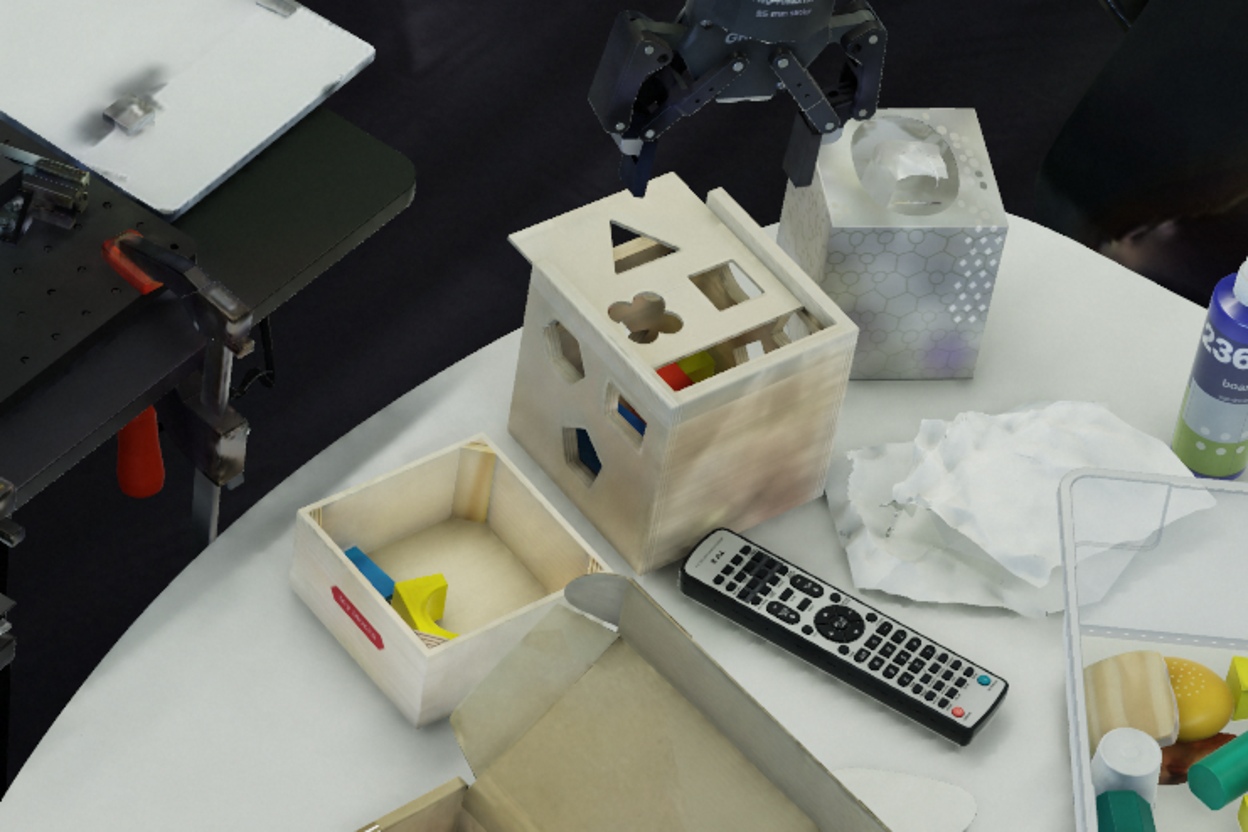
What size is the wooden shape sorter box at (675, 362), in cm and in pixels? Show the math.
Physical size ≈ 21.7 cm
Opposite edges: (602, 198), (749, 528)
Size in pixels = sqrt((749 - 602)^2 + (528 - 198)^2) = 361 px
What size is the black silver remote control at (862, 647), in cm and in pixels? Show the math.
Physical size ≈ 20.8 cm
Opposite edges: (688, 552), (993, 718)
Size in pixels = sqrt((993 - 688)^2 + (718 - 552)^2) = 347 px
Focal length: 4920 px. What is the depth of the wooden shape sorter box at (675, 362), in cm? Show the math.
Distance from the camera = focal length * physical size / size in pixels = 4920 * 21.7 / 361 = 295.7 cm
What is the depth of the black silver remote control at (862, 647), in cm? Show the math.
Distance from the camera = focal length * physical size / size in pixels = 4920 * 20.8 / 347 = 294.9 cm
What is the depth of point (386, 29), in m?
4.40
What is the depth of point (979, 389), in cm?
308.5
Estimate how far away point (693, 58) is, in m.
2.46
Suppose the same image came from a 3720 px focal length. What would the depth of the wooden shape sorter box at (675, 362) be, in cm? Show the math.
Distance from the camera = focal length * physical size / size in pixels = 3720 * 21.7 / 361 = 223.6 cm
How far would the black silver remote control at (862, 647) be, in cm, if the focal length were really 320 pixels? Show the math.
Distance from the camera = focal length * physical size / size in pixels = 320 * 20.8 / 347 = 19.2 cm
